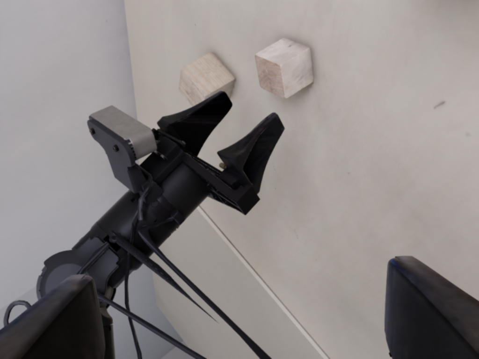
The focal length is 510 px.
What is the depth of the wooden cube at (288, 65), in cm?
50.1
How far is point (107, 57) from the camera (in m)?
0.851
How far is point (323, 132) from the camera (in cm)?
55.0
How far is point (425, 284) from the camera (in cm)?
10.3
